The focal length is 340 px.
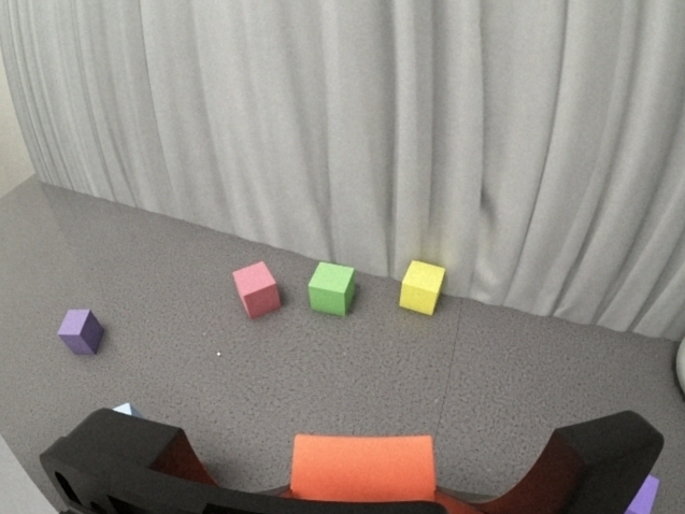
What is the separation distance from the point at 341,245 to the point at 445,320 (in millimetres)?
208

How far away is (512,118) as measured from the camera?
329 millimetres

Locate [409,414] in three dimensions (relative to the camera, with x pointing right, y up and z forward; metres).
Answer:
(0.079, -0.193, 0.382)

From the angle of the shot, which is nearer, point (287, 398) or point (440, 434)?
point (440, 434)

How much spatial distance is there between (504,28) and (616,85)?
0.465 ft

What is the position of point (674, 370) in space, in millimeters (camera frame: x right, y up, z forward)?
(551, -203, 355)

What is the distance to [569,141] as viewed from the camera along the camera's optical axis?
0.315 m

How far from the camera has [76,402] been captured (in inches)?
14.50

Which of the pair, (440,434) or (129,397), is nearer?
(440,434)

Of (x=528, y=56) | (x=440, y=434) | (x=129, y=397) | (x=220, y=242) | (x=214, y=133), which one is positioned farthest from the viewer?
(x=220, y=242)

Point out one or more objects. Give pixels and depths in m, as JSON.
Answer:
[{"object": "purple block", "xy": [77, 337], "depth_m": 0.405}, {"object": "red block", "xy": [258, 277], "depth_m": 0.493}, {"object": "green block", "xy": [340, 284], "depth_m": 0.484}, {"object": "yellow block", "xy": [416, 281], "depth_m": 0.485}]

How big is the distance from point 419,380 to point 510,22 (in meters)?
0.440

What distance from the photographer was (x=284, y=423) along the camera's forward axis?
0.378 meters

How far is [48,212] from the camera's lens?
30.91 inches

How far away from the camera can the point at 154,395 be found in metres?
0.396

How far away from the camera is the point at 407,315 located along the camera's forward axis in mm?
503

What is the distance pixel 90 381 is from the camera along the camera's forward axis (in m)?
0.400

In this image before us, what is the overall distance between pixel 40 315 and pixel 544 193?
885mm
